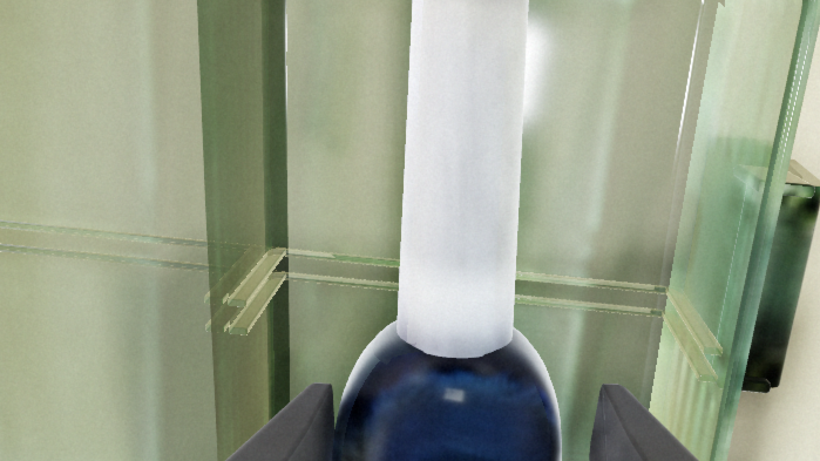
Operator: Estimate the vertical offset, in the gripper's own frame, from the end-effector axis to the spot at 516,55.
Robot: Up by 5.1 cm
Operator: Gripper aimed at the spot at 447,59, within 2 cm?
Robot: No
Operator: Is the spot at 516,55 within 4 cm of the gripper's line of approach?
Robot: No
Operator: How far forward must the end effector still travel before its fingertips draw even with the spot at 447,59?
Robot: 0.6 cm
